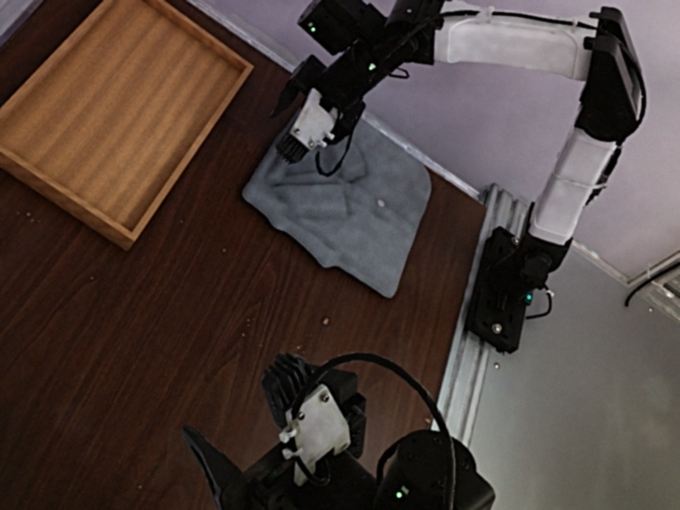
For this image, is the camera closer to the spot at pixel (428, 439) or not, when compared with the wooden tray at (58, 194)? Answer: Yep.
What distance separates the spot at pixel (212, 238) from the camera? No need to be exact. Answer: 119 cm.
Report the depth value at the spot at pixel (480, 36). No need to be exact. Answer: 109 cm.
Report the depth value at the spot at pixel (518, 482). No need to be exact. Answer: 126 cm.
What distance is the spot at pixel (235, 393) from the camera at? No need to be exact. Answer: 110 cm.
Could you check if the spot at pixel (32, 435) is closer to the camera than 200 cm? Answer: Yep.
please estimate depth for the spot at pixel (633, 448)
No need to be exact. Answer: 141 cm.
